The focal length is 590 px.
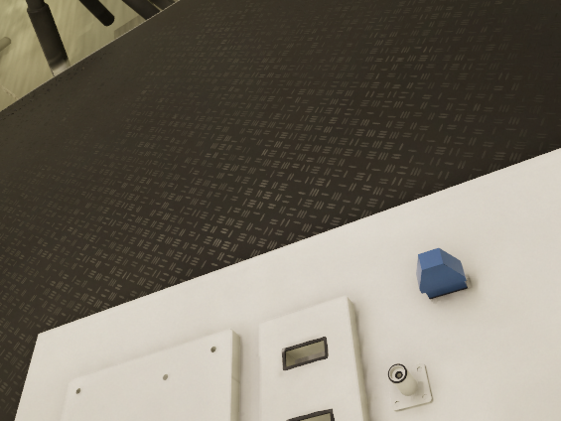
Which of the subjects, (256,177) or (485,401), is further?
(256,177)

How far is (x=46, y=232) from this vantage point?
49.0 cm

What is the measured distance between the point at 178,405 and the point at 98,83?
415 mm

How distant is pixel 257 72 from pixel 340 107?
0.106 m

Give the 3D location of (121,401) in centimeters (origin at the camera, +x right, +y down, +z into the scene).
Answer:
(-8.5, 10.2, 32.0)

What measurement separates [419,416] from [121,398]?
162 mm

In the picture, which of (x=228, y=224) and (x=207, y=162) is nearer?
(x=228, y=224)

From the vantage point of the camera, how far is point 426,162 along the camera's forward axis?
13.30 inches

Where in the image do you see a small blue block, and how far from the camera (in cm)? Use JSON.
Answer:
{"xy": [438, 265], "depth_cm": 25.4}

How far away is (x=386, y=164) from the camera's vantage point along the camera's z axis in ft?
1.155

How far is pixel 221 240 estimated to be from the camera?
15.04 inches

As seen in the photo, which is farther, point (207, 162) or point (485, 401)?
point (207, 162)

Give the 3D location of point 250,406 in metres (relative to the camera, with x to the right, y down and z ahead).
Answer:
(-0.014, 0.095, 0.290)

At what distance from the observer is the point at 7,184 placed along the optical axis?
1.896 feet

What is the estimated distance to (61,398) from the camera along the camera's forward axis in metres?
0.356

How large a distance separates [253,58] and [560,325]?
1.121ft

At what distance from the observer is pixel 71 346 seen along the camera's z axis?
1.245ft

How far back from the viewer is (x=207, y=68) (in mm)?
528
